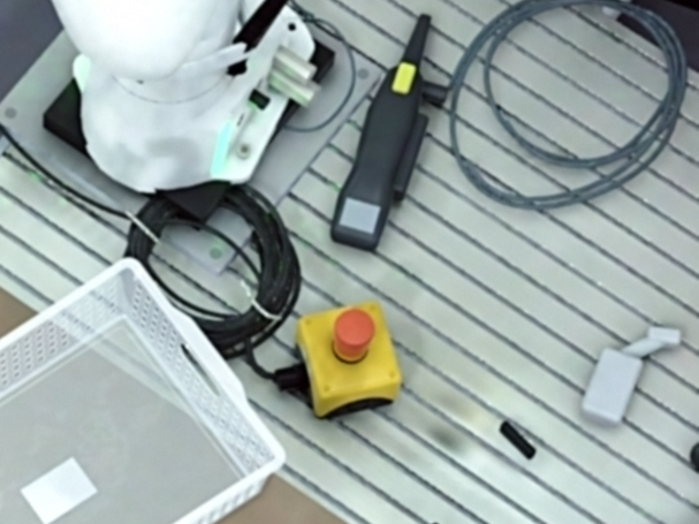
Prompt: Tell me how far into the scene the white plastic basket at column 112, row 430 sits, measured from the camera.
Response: about 2.52 m

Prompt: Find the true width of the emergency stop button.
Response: about 0.10 m

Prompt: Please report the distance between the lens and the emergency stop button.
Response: about 2.61 m

